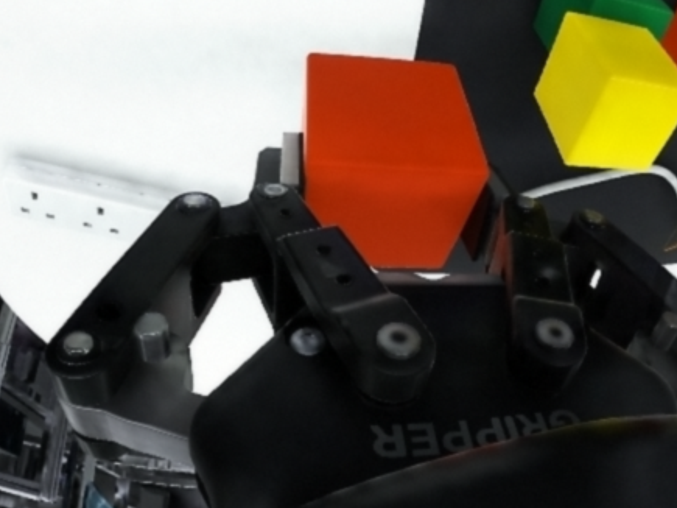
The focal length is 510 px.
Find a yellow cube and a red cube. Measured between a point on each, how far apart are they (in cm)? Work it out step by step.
Yellow cube: at (617, 95), depth ≈ 17.0 cm
Red cube: at (372, 175), depth ≈ 12.9 cm
Gap across the image ≈ 10.9 cm
Depth gap = 17.0 − 12.9 = 4.1 cm
Straight-line distance = √(gap across the image² + depth gap²) = √(10.9² + 4.1²) = 11.6 cm
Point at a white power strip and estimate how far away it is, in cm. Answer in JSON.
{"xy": [59, 187], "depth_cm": 34.1}
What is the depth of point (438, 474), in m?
0.037
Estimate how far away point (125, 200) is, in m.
0.354
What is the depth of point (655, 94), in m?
0.168
